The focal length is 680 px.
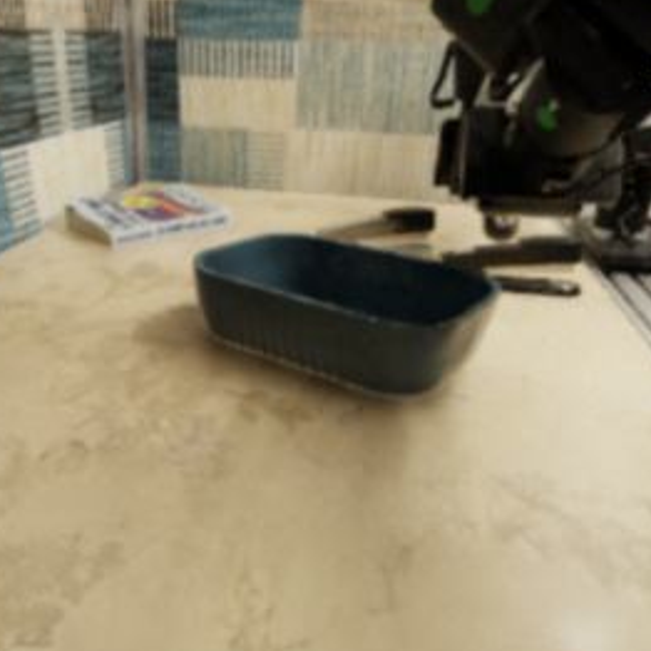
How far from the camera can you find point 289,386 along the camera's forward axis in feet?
1.702

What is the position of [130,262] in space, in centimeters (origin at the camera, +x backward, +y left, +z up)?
(-78.0, 23.2, 7.4)

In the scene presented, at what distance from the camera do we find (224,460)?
41.7 centimetres

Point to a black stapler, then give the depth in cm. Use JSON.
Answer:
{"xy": [560, 249], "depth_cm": 75.3}

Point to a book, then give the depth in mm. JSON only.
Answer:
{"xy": [122, 212], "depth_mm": 888}

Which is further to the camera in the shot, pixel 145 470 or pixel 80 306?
pixel 80 306

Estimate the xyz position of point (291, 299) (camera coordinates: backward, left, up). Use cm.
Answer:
(-50.7, 2.7, 1.8)

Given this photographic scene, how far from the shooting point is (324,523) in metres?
0.371

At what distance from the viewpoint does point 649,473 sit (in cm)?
45.1

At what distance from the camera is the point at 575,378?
0.574 m

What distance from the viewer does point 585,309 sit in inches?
28.87

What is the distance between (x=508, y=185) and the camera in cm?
48.4

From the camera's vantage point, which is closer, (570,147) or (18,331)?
(570,147)

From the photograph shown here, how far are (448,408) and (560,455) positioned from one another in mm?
83

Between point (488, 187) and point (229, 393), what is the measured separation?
9.13 inches

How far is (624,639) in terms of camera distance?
31.7cm

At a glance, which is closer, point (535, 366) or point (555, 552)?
point (555, 552)

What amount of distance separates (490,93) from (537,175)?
61 mm

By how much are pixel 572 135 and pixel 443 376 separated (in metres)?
0.189

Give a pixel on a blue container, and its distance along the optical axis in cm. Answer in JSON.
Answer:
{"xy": [381, 324], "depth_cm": 47.4}
